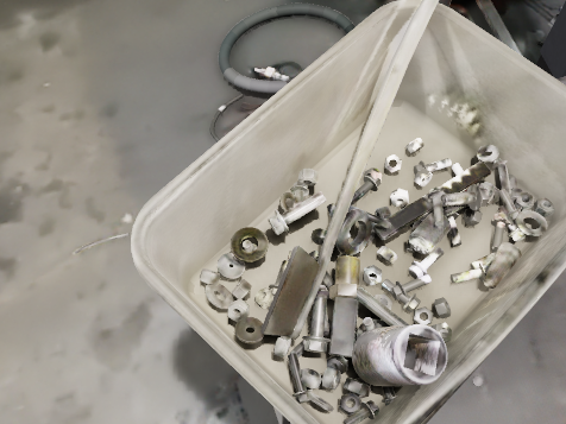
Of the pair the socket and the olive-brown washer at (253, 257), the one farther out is the olive-brown washer.
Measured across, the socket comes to 1 in.
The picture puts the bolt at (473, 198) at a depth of 13 in.
